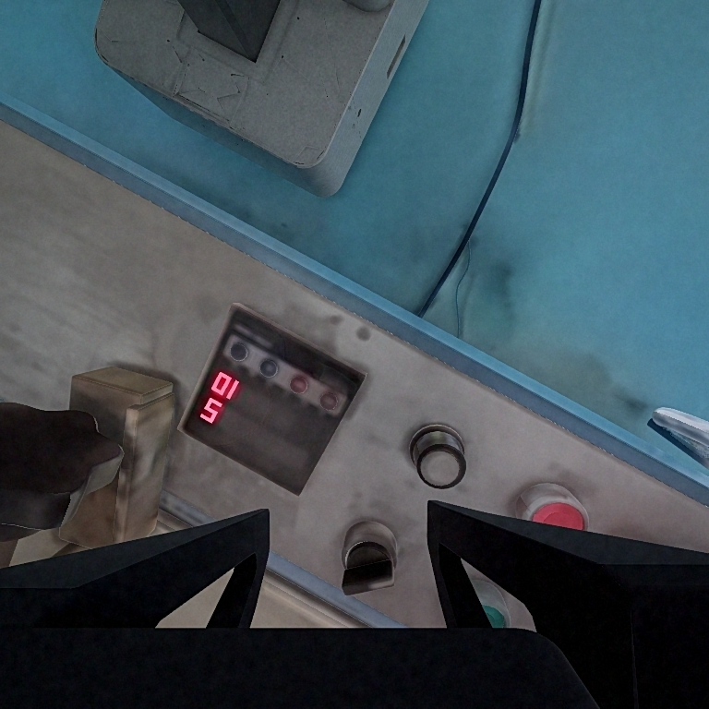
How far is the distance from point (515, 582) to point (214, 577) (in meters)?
0.06

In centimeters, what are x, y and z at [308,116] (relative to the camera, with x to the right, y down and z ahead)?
(-8.4, -43.7, 61.1)

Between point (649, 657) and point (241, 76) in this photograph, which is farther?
point (241, 76)

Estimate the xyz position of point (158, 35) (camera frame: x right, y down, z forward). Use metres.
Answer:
(-0.363, -0.590, 0.615)

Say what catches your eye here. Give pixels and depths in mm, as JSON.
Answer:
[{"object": "shiny handwheel", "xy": [686, 428], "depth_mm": 278}, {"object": "black selector switch", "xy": [373, 558], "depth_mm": 166}, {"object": "black dial", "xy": [430, 463], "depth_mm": 151}]

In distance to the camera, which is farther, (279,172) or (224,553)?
(279,172)

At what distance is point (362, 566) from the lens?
0.544 ft

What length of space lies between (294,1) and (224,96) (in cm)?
19.9

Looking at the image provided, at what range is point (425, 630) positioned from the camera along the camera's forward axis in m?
0.03

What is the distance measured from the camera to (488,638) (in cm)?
3.1

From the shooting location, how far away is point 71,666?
0.03m

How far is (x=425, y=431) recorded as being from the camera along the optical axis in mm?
165

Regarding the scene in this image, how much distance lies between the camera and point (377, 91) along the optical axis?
27.66 inches

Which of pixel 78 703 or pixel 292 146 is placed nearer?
pixel 78 703

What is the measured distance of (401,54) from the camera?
0.72 meters

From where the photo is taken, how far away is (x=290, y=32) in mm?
591

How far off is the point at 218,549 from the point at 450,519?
0.05 metres

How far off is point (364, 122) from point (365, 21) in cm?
16.4
